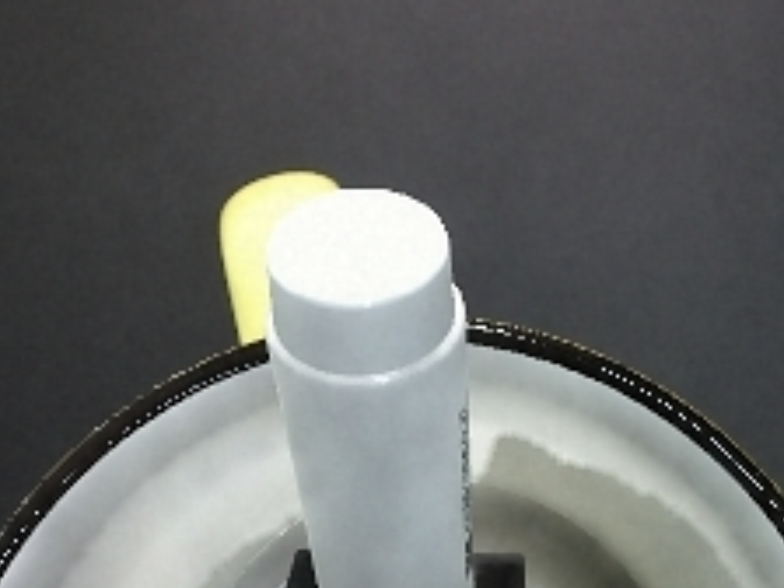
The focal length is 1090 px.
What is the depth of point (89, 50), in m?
0.215
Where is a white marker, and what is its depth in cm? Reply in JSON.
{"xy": [341, 404], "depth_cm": 7.6}
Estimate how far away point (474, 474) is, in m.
0.171
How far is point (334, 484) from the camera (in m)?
0.083
